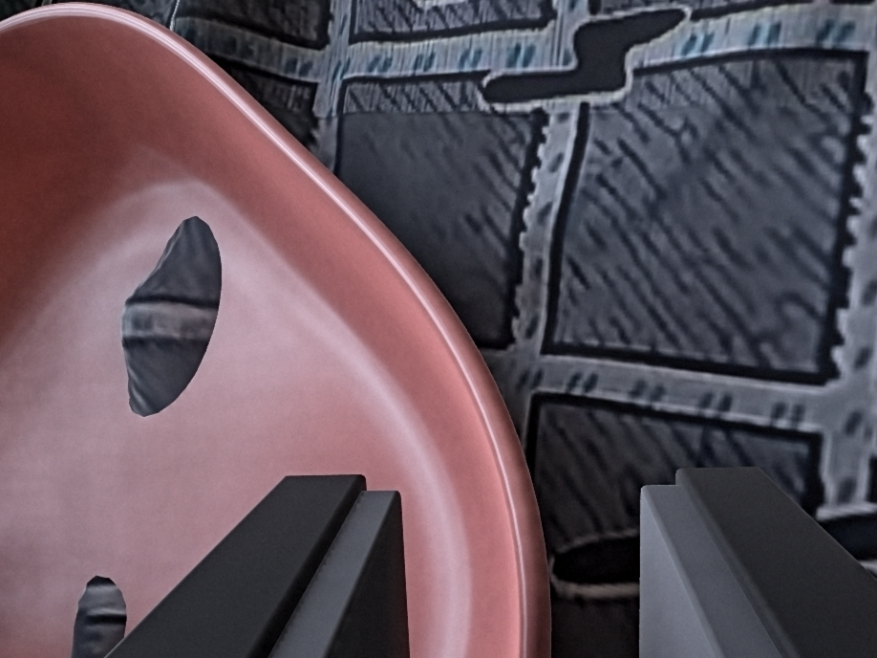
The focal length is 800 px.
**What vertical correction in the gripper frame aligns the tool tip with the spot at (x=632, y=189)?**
3.7 centimeters up

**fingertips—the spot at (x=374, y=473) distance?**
4.6 centimeters

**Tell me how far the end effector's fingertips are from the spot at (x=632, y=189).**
5.9 centimeters

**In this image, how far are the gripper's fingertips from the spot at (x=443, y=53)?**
8.5 centimeters

